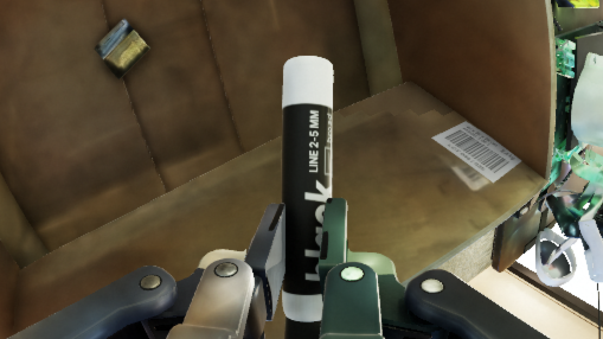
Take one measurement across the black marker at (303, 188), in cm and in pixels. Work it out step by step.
Real span ≈ 1.7 cm
Opposite edges: (281, 188), (331, 188)
Apparent span = 331 - 281 = 50 px
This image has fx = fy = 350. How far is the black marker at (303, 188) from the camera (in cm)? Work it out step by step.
Depth = focal length · real span / apparent span = 350 · 1.7 / 50 = 11.9 cm
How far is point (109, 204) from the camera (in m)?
0.320
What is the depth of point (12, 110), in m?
0.245
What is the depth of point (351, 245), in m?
0.214
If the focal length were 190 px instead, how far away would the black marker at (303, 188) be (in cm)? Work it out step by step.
Depth = focal length · real span / apparent span = 190 · 1.7 / 50 = 6.5 cm
